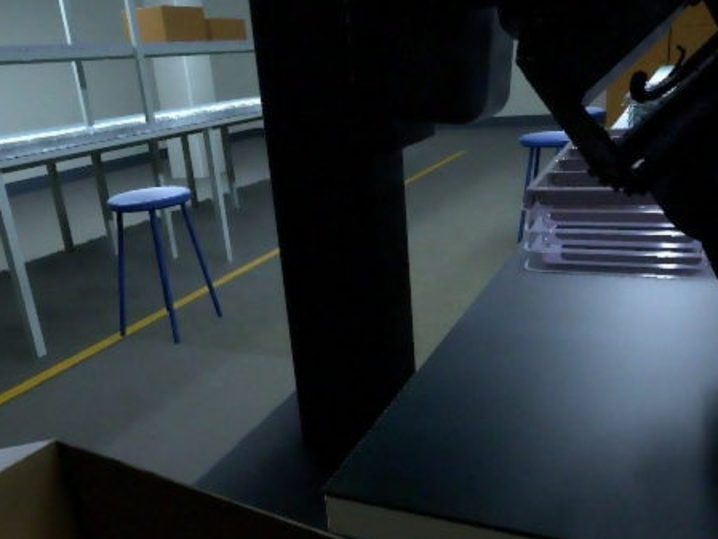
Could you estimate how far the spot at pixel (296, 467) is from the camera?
approximately 115.0 centimeters
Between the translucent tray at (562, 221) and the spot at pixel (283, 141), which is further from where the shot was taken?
the spot at pixel (283, 141)
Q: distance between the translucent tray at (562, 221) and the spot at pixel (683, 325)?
approximately 17.1 centimeters
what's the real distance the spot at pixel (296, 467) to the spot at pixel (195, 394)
approximately 108.0 centimeters
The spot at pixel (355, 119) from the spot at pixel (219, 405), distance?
approximately 135.1 centimeters
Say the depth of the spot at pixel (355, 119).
approximately 94.6 centimeters
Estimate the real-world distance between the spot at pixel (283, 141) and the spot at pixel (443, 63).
approximately 28.5 centimeters
